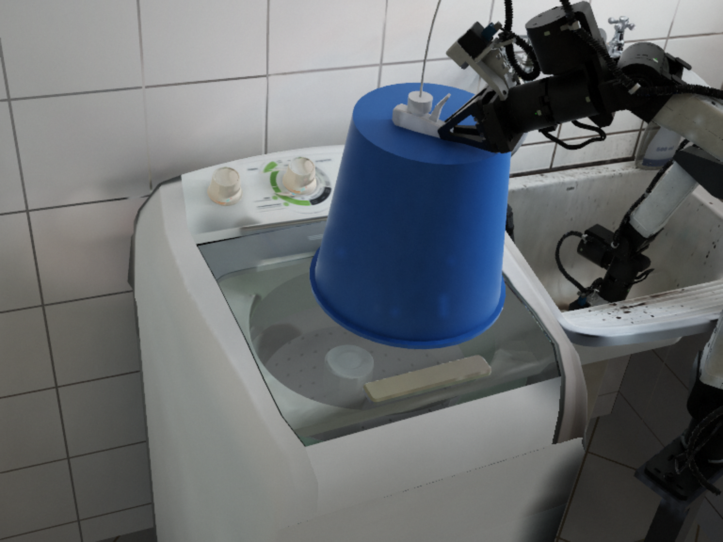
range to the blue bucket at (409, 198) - 1.16 m
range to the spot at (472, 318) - 1.29 m
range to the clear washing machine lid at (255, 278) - 1.36 m
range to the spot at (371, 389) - 1.21 m
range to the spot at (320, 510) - 1.19 m
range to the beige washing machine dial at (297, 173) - 1.49 m
